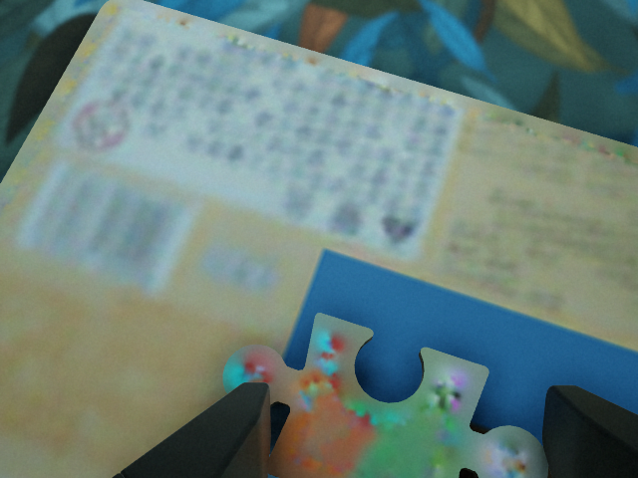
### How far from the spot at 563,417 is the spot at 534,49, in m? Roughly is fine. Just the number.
0.09

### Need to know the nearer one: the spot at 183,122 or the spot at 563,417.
spot at 563,417

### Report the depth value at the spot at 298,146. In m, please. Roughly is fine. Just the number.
0.14

